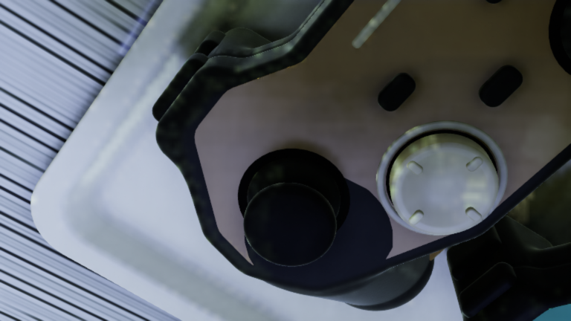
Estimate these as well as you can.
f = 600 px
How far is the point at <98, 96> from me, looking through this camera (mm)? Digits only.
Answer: 155
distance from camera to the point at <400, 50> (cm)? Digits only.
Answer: 11.2
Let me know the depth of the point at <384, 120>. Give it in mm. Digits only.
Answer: 118
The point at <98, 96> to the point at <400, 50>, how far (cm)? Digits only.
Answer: 8.2
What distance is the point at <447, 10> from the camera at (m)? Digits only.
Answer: 0.108
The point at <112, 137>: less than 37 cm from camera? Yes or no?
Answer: yes
